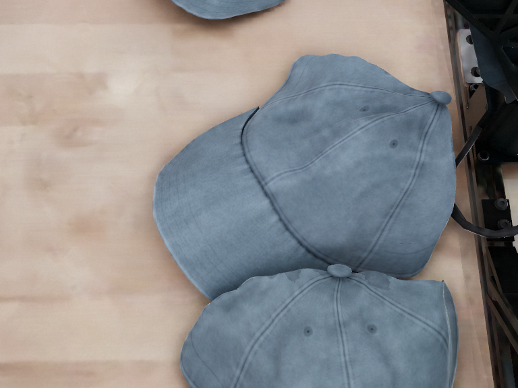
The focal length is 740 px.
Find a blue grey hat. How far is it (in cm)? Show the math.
Pixel: (322, 172)
Endpoints: (153, 190), (454, 155)
Span in pixels = sqrt((454 - 153)^2 + (190 - 155)^2) = 303 px
True span: about 21.4 cm
Depth = focal length * true span / span in pixels = 740 * 21.4 / 303 = 52.3 cm
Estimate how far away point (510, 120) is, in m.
0.519
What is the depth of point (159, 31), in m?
0.617
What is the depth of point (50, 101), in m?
0.592
